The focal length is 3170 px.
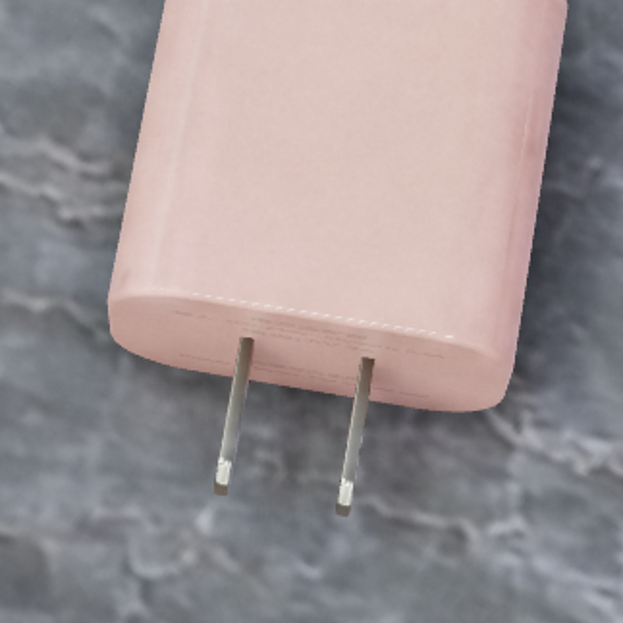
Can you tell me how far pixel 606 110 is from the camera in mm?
355

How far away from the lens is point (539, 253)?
35.0 centimetres

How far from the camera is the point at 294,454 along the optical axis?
343 millimetres

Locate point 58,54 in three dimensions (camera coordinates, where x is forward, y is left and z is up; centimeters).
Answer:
(35.5, 2.8, 2.9)

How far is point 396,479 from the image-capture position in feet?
1.12

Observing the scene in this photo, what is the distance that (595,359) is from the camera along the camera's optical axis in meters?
0.35

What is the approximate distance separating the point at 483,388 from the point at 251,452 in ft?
0.09

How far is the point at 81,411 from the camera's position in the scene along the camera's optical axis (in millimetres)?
343

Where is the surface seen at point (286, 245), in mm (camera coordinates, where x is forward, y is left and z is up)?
(321, 3, 7)

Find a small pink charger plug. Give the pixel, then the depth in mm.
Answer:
(297,62), 327 mm

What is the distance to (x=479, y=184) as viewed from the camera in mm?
324

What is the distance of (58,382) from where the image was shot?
1.130ft
